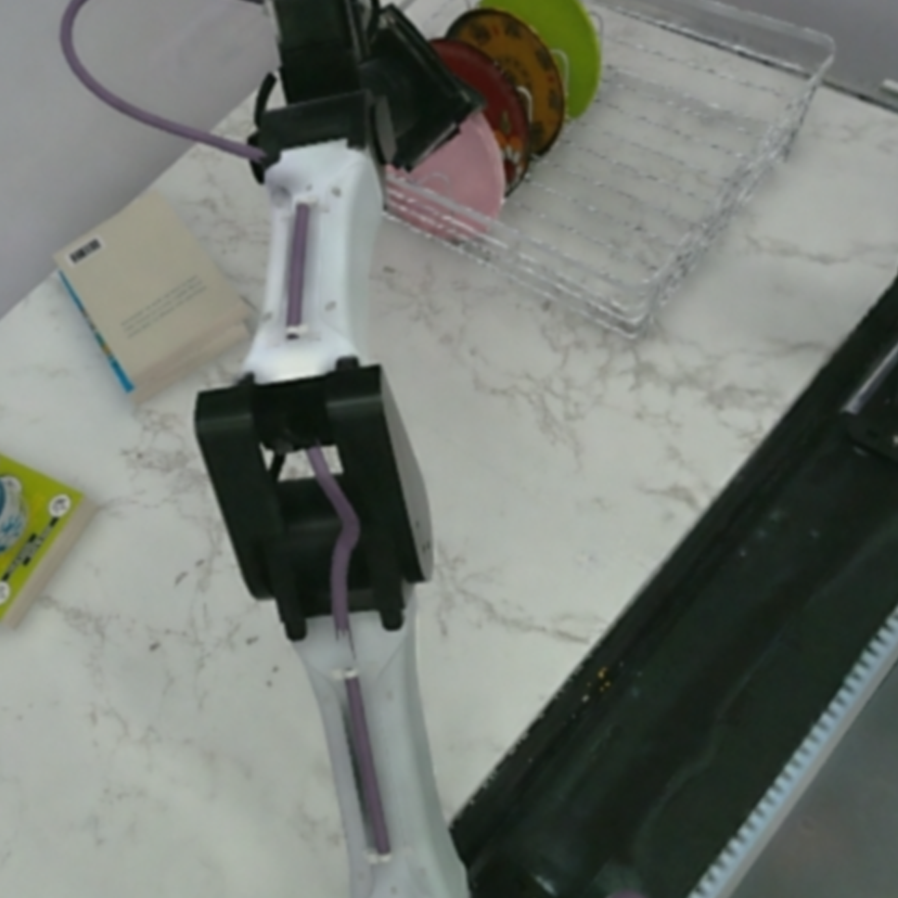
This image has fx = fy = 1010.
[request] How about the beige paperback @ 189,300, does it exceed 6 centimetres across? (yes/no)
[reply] yes
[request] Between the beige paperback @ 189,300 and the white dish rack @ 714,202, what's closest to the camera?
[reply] the white dish rack
